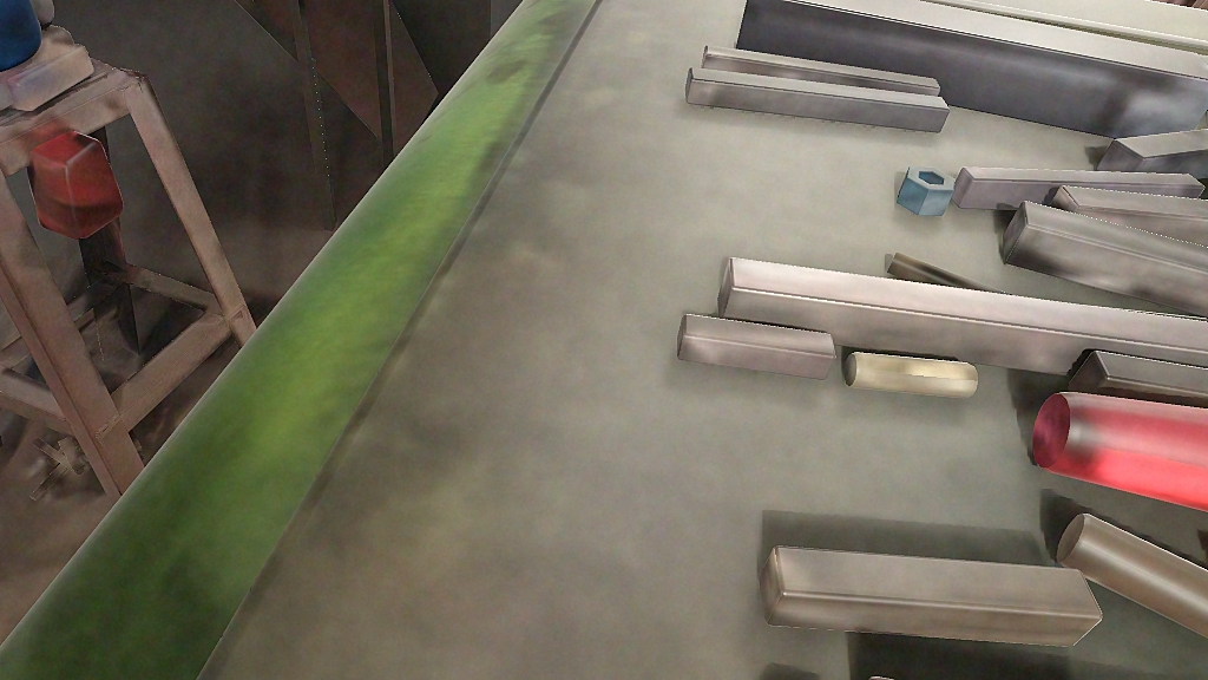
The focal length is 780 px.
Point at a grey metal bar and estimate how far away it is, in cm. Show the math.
Location: (1050, 234)
Edges: (1102, 289), (1118, 224)
Size in pixels = √((1118 - 1102)² + (289 - 224)²) = 67 px
Actual size ≈ 1.4 cm
Distance = focal length × actual size / size in pixels = 780 × 1.4 / 67 = 16.3 cm
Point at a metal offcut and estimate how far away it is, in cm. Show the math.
Location: (827, 603)
Edges: (759, 584), (1099, 608)
Size in pixels = √((1099 - 759)² + (608 - 584)²) = 341 px
Actual size ≈ 4.1 cm
Distance = focal length × actual size / size in pixels = 780 × 4.1 / 341 = 9.4 cm
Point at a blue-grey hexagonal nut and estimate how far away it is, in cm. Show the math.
Location: (914, 196)
Edges: (902, 180), (948, 201)
Size in pixels = √((948 - 902)² + (201 - 180)²) = 51 px
Actual size ≈ 1.1 cm
Distance = focal length × actual size / size in pixels = 780 × 1.1 / 51 = 16.8 cm
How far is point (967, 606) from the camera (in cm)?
9.3
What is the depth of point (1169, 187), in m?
0.181
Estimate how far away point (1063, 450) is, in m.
0.114
